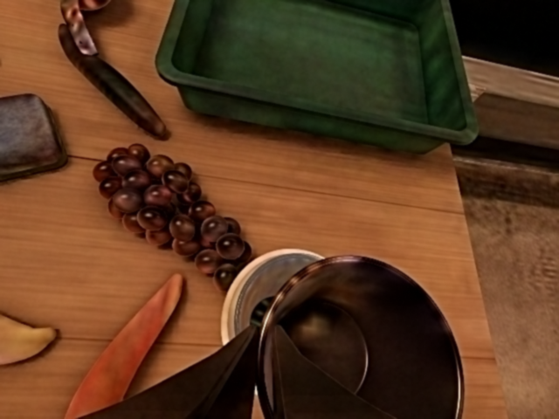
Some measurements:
### What forward advance puts the fingertips level with the orange carrot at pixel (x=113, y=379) in inches?
around 1.7 inches

### Is the orange carrot to the gripper's left or to its right?
left

### To line the tool tip up with the orange carrot, do you move up or down in the image?
down

